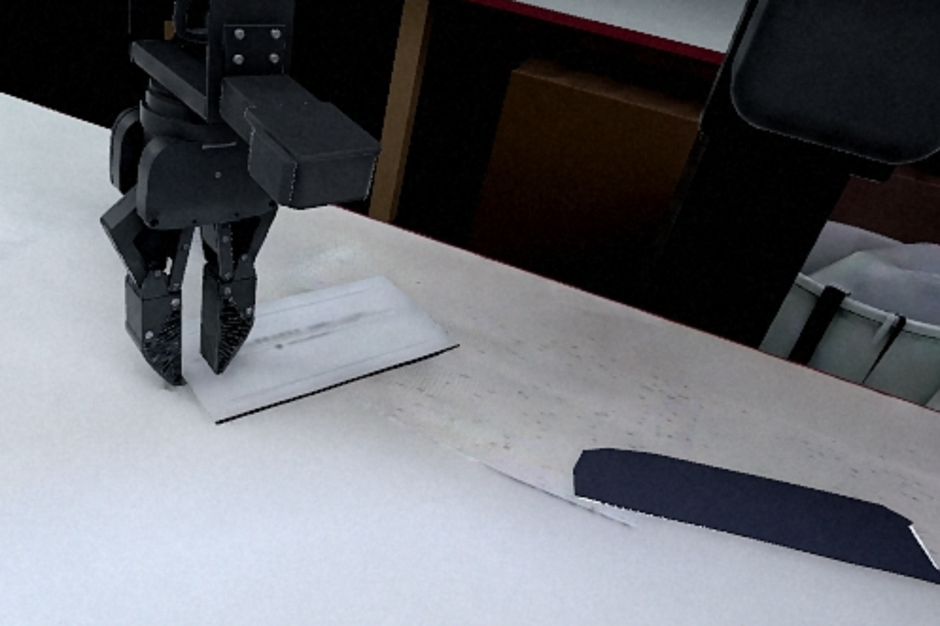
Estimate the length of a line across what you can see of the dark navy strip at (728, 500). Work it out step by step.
Real size ≈ 22.1 cm
Opposite edges: (575, 464), (926, 548)
Size in the image = √((926 - 575)² + (548 - 464)²) = 361 px
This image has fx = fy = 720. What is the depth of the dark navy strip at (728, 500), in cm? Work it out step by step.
Distance from the camera = focal length · real size / size in the image = 720 · 22.1 / 361 = 44.1 cm
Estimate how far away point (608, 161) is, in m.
2.21
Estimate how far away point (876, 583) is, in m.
0.42
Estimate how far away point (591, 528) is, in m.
0.41
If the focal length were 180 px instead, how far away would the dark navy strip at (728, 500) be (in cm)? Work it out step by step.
Distance from the camera = focal length · real size / size in the image = 180 · 22.1 / 361 = 11.0 cm
